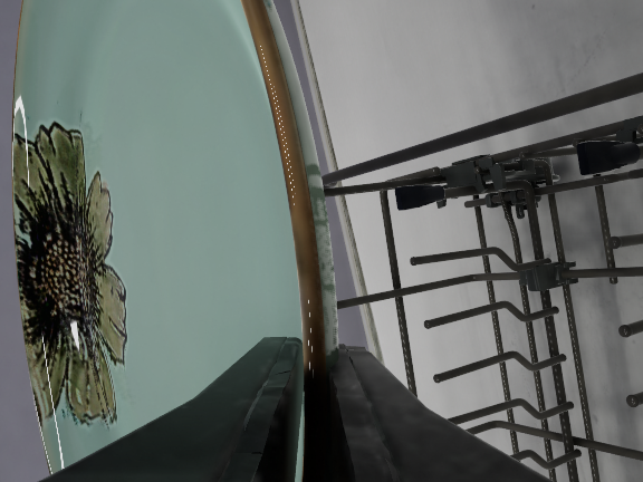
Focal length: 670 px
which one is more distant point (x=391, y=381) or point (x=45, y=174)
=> Point (x=45, y=174) is farther.
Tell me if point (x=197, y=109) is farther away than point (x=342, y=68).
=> No
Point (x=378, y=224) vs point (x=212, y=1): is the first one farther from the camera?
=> Yes
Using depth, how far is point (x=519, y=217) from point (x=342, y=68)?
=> Around 10.3 inches.
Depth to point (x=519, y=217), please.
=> I'd say 14.3 inches.
